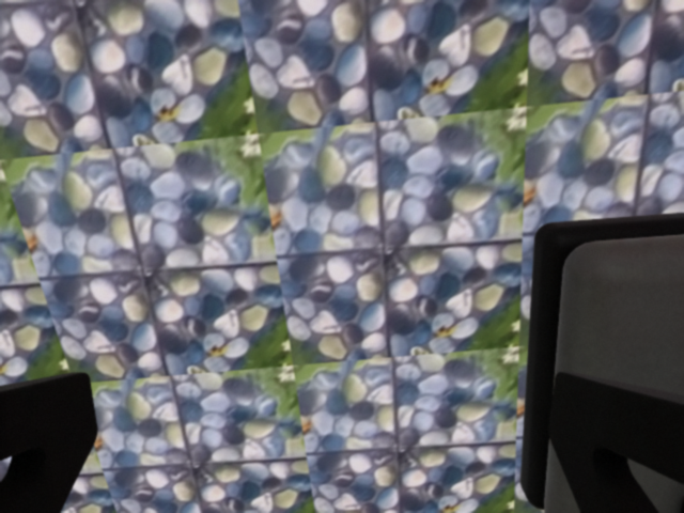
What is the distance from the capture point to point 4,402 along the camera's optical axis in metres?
0.063

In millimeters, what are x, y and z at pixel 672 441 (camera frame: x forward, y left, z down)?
(55, -42, 23)

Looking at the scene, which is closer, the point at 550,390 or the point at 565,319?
the point at 565,319

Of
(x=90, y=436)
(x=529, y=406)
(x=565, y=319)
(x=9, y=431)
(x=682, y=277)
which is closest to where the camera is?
(x=9, y=431)

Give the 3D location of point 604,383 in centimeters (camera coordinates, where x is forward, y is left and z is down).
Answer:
(7.0, -4.2, 2.0)

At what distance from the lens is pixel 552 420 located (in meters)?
0.086

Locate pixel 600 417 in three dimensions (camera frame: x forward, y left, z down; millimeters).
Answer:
(70, -41, 25)

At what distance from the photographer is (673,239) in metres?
0.533

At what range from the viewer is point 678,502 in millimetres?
610

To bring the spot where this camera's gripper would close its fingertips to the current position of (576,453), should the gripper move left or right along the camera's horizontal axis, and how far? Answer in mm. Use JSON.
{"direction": "right", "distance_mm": 45}

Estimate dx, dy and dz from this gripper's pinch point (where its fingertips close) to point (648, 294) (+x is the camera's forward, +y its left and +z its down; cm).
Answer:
(42.6, -36.0, 1.6)

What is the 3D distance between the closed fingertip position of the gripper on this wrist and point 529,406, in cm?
71.3

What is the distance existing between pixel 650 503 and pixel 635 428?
16mm

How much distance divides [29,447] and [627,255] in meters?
0.590

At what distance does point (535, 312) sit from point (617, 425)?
631 mm

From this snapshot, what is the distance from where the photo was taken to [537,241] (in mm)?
623

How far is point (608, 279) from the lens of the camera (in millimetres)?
512

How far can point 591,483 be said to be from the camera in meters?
0.072

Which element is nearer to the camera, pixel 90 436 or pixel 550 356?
pixel 90 436

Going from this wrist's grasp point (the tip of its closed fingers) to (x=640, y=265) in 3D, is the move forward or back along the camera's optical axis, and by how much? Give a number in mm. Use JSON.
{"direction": "forward", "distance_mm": 423}

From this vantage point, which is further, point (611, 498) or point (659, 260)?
point (659, 260)

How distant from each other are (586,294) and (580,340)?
0.205ft

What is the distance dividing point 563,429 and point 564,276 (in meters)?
0.542

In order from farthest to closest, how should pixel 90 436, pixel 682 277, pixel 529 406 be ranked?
pixel 529 406 → pixel 682 277 → pixel 90 436

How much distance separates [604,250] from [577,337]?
113 mm

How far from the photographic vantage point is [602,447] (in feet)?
0.232

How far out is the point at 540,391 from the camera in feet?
2.182
